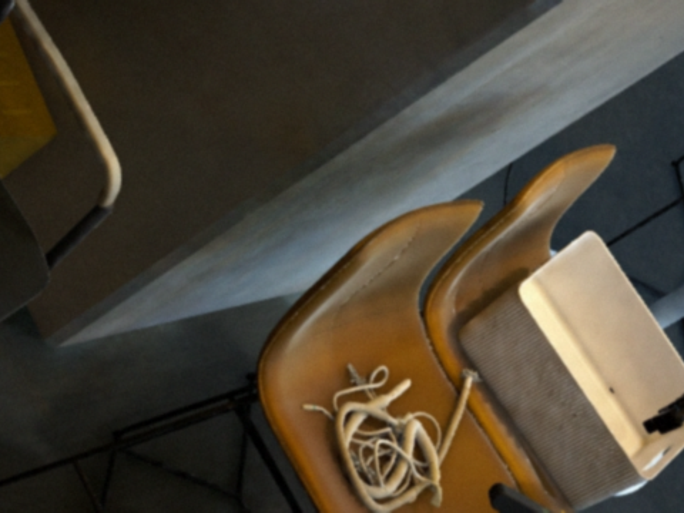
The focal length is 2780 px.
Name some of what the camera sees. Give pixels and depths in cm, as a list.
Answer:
- brown leather chair (317, 352): 433.5 cm
- white bin (580, 318): 477.1 cm
- beige rope (344, 409): 429.5 cm
- thick white rope (431, 458): 439.0 cm

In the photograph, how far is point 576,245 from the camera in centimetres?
471.6

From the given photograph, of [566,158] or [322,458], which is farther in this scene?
[566,158]

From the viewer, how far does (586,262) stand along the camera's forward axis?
4726mm

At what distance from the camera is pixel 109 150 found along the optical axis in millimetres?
4311

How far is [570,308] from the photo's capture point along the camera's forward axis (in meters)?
4.774

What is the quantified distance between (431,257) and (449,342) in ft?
0.735

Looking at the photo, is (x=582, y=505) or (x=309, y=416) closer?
(x=309, y=416)

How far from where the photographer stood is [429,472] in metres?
4.386

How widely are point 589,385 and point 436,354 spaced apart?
1.203 ft

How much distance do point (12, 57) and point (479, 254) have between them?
2.927 ft

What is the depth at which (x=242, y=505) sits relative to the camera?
5109mm

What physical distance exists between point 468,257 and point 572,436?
1.121ft

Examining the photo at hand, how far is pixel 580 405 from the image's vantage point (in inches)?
176.75

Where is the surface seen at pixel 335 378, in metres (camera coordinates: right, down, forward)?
(-0.010, 0.191, 4.370)

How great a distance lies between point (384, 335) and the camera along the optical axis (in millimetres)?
4457

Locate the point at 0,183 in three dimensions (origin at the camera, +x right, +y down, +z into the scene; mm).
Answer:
(-539, -116, 4398)

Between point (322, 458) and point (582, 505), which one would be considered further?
point (582, 505)
